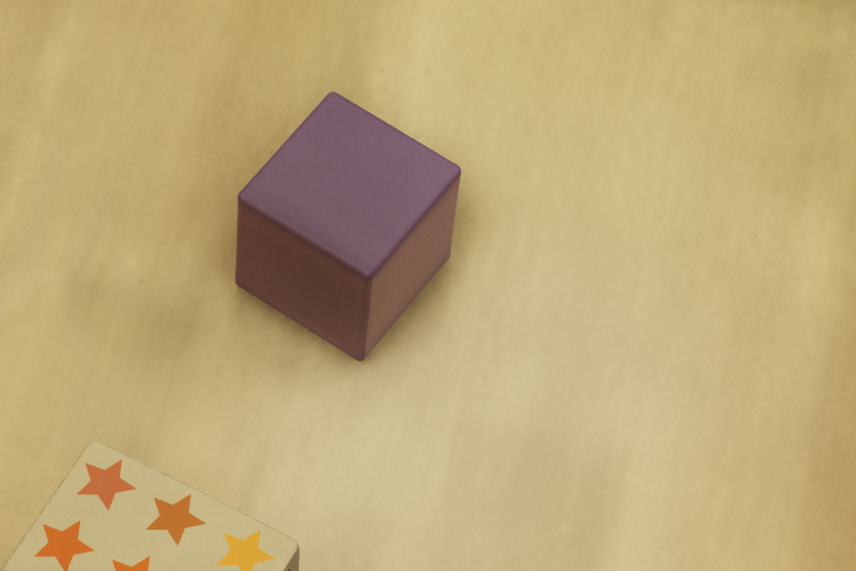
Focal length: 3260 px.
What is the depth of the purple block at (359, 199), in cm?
52.3
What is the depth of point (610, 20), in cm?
55.9
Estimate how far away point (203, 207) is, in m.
0.53
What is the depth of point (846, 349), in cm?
52.2
